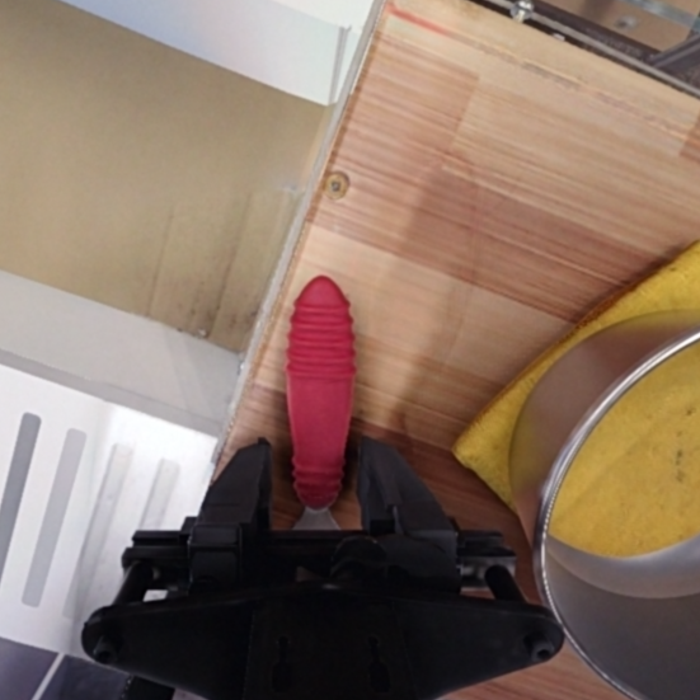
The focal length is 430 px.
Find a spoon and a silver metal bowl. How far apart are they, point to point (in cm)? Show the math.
Spoon: at (327, 405), depth ≈ 14.0 cm
Silver metal bowl: at (653, 615), depth ≈ 13.9 cm
Gap across the image ≈ 12.6 cm
Depth gap = 14.0 − 13.9 = 0.1 cm
Straight-line distance = √(gap across the image² + depth gap²) = √(12.6² + 0.1²) = 12.6 cm
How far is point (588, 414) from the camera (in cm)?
9.8
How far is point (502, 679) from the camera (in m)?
0.181
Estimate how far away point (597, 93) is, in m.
0.132
